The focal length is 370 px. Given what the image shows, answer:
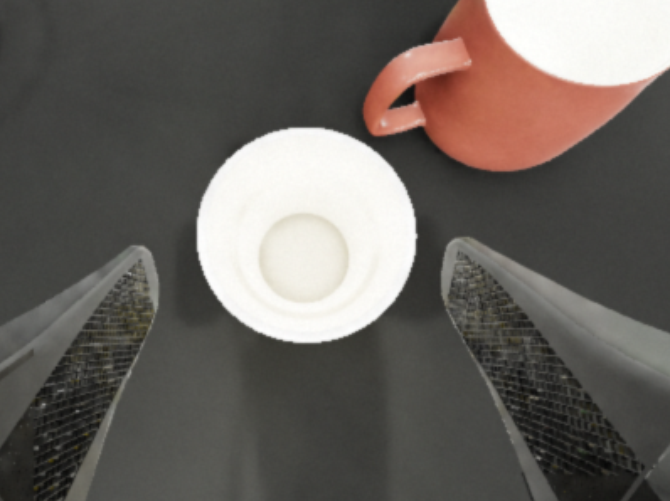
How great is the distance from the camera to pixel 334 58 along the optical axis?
232 millimetres

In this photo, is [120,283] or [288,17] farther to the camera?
[288,17]

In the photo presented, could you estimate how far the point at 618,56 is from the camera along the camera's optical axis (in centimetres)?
19.0

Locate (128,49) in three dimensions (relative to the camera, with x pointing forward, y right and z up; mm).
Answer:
(219, -141, 137)

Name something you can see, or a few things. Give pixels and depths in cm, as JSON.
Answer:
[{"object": "paper cup", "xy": [300, 221], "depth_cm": 20.4}, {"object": "red mug", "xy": [608, 4], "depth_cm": 18.3}]

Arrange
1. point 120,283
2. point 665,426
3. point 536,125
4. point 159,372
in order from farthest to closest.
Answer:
point 159,372 → point 536,125 → point 120,283 → point 665,426

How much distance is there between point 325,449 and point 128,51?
270 mm

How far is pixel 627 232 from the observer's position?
23.3cm

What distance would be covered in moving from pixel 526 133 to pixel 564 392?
0.130 metres

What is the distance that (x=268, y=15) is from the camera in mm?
232

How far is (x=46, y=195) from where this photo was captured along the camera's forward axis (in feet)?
0.658

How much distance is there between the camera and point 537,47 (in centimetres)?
22.5

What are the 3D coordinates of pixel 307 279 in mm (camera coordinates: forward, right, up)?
(200, -18, -14)

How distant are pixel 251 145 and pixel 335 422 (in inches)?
5.87

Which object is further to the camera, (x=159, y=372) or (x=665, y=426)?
(x=159, y=372)

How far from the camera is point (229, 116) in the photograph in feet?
0.719

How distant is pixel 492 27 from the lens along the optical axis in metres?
0.144

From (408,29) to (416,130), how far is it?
7.3cm
